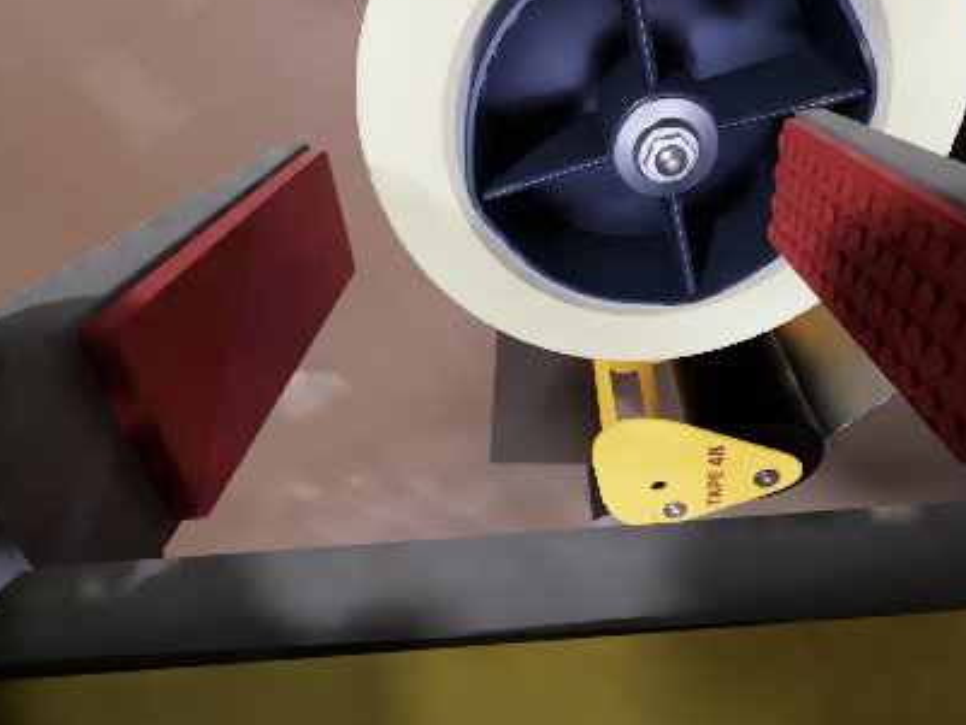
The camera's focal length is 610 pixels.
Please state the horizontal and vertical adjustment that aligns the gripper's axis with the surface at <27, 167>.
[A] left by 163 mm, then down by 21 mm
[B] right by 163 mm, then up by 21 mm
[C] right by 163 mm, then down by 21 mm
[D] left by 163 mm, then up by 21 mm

[A]

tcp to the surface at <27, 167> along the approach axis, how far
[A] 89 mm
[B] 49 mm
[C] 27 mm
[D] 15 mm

[A]

